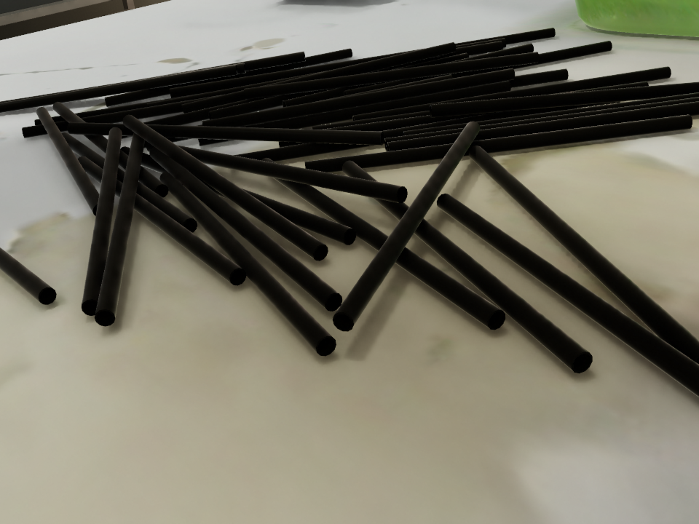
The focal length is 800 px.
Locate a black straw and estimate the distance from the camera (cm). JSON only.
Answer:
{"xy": [645, 340], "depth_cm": 13.9}

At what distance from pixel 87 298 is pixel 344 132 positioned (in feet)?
0.35

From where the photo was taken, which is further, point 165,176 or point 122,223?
point 165,176

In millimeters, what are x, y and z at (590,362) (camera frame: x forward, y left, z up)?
(139, -41, -17)

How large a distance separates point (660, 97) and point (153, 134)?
0.16 metres

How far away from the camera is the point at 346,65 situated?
1.098 ft

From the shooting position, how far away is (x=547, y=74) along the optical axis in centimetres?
30.0

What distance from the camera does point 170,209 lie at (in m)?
0.21

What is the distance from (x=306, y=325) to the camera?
154mm

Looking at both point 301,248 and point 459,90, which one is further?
point 459,90

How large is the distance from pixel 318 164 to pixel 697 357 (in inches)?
5.14

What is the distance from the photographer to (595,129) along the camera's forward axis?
23.9 centimetres

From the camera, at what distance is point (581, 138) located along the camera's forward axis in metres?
0.24

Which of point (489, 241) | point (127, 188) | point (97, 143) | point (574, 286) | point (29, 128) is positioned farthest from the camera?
point (29, 128)

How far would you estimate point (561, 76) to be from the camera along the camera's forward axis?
0.987ft

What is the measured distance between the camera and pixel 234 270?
0.18 meters

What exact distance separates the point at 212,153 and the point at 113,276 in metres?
0.08

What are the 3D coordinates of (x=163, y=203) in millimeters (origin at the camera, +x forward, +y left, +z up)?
(220, 52, 16)
